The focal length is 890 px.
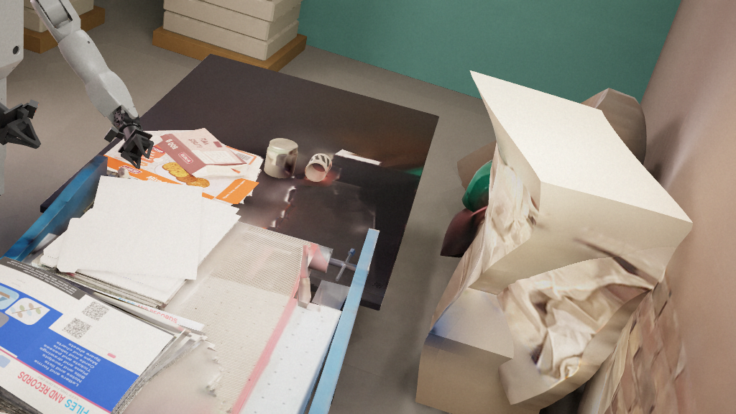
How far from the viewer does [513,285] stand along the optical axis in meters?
2.884

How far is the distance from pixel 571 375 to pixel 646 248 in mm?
506

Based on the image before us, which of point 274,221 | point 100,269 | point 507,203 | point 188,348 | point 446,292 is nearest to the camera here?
point 188,348

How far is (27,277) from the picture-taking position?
6.942 ft

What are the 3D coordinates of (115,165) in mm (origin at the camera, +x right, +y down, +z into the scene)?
(-854, -140, 2991)

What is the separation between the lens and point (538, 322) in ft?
9.499

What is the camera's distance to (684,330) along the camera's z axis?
7.647 feet

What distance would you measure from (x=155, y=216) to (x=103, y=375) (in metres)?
0.756

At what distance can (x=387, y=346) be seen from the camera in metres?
3.593

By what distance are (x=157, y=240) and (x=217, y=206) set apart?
10.81 inches

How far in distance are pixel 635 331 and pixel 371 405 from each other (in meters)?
1.062

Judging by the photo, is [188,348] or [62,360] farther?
[188,348]

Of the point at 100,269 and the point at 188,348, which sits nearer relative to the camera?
the point at 188,348

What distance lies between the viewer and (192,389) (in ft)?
6.868

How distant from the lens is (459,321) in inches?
117.42

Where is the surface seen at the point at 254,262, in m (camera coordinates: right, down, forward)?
(-0.331, 0.162, 2.576)

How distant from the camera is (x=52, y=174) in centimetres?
416.8
